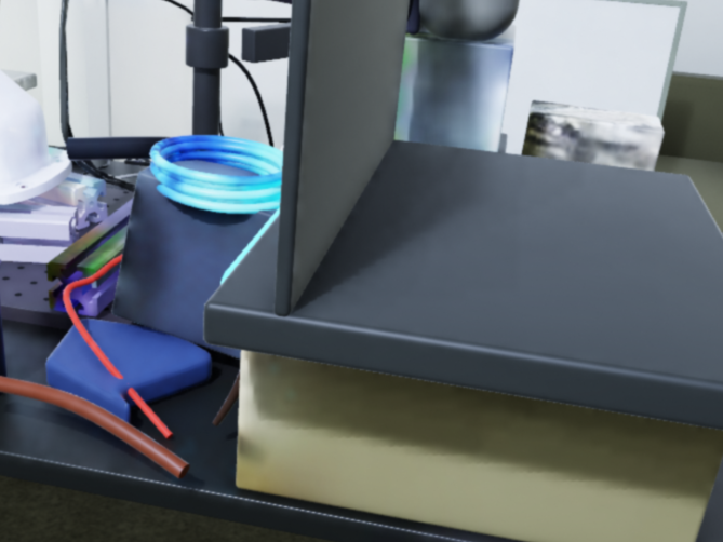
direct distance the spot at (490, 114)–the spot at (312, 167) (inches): 15.2
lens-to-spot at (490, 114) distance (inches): 30.4
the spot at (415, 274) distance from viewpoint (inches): 18.6
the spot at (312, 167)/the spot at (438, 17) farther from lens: spot at (438, 17)
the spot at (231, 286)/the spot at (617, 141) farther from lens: spot at (617, 141)
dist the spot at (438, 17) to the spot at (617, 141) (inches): 10.8
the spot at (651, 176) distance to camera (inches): 27.4
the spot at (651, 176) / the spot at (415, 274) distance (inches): 11.8
